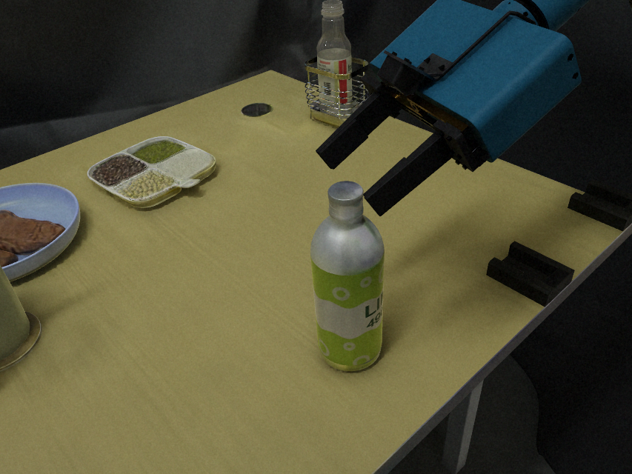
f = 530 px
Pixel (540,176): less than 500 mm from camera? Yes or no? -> No
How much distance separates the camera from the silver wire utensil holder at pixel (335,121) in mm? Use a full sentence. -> The camera sees the silver wire utensil holder at pixel (335,121) at a depth of 935 mm.
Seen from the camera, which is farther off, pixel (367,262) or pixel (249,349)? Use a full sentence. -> Of pixel (367,262) and pixel (249,349), the more distant from the viewpoint is pixel (249,349).
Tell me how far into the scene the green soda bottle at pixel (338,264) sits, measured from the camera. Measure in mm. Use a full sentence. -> Seen from the camera, the green soda bottle at pixel (338,264) lies at a depth of 441 mm.
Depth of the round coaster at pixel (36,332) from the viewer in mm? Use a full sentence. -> The camera's distance to the round coaster at pixel (36,332) comes out to 589 mm.
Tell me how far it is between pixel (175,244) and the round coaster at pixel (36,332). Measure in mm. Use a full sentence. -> The distance separating pixel (175,244) and the round coaster at pixel (36,332) is roughly 197 mm.
